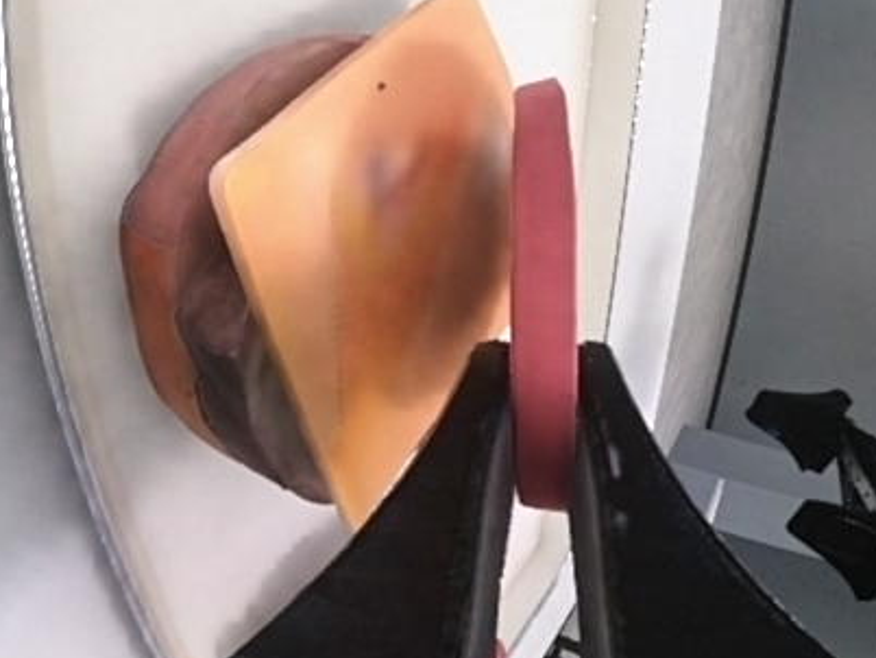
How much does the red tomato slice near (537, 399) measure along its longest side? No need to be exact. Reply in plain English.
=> Measured end to end, the red tomato slice near (537, 399) is approximately 7 centimetres.
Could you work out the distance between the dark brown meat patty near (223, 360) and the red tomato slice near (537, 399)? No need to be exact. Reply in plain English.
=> A straight line from the dark brown meat patty near (223, 360) to the red tomato slice near (537, 399) would be 5 centimetres long.
